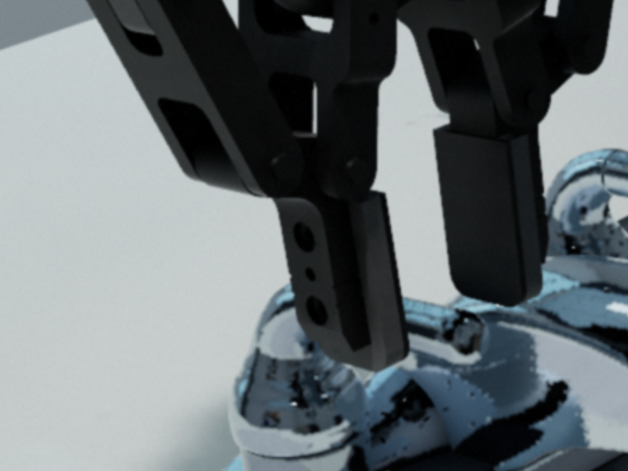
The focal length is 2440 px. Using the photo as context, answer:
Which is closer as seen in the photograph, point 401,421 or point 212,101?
point 212,101

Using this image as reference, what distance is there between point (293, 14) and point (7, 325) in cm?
28.4

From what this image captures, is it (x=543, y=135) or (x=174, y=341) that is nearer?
(x=174, y=341)

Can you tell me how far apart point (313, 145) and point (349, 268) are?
1.09 inches

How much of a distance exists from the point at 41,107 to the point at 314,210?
1.680ft

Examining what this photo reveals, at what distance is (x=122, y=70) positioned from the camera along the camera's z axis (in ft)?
3.322

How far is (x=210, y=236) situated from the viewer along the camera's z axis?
2.627 ft

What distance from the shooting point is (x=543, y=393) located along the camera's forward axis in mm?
550

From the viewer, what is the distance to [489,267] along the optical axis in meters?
0.520

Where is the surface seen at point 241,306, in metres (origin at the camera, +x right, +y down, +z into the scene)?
(-0.022, 0.021, 0.736)

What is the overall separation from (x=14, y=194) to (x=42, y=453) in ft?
0.772

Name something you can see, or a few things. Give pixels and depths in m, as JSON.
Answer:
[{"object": "chrome faucet", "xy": [414, 449], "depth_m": 0.580}]

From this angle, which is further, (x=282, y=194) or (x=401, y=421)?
(x=401, y=421)

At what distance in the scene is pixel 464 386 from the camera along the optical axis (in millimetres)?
571

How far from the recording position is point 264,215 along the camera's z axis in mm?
813

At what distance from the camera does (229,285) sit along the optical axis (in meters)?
0.755

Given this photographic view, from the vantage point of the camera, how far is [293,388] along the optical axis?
560mm

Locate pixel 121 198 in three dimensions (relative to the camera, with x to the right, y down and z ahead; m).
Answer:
(-0.067, -0.013, 0.853)
